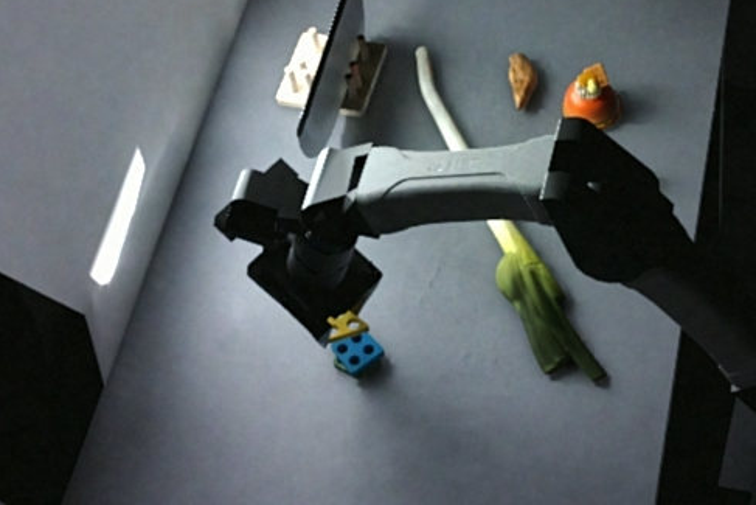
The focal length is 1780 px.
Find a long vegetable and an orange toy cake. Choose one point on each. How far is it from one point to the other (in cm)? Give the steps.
Long vegetable: pixel (522, 274), depth ≈ 188.7 cm
Orange toy cake: pixel (599, 97), depth ≈ 200.9 cm
Offset in the image plane ≈ 21.3 cm
Depth offset = 200.9 − 188.7 = 12.2 cm
Distance = √(offset in the image plane² + depth offset²) = √(21.3² + 12.2²) = 24.5 cm
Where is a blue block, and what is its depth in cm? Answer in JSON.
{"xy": [364, 358], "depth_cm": 185.0}
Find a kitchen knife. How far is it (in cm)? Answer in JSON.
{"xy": [311, 137], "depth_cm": 193.8}
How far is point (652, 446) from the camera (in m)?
1.774
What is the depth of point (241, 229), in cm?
163.5
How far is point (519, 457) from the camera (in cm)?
178.1
